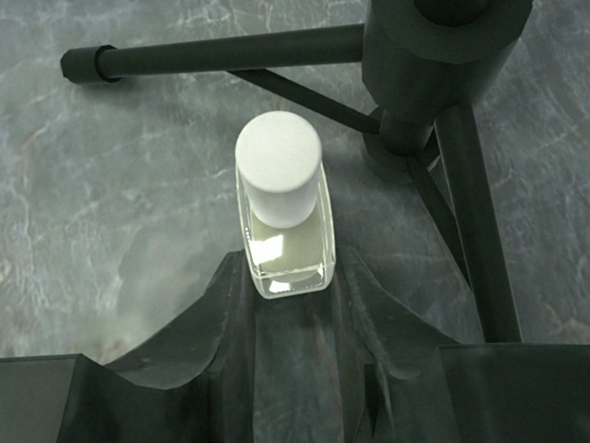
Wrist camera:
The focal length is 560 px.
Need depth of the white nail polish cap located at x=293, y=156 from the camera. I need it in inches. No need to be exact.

4 in

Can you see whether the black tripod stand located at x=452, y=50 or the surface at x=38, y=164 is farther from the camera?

the surface at x=38, y=164

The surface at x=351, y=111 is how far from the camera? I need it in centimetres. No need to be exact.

15 cm

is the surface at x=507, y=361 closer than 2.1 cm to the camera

no

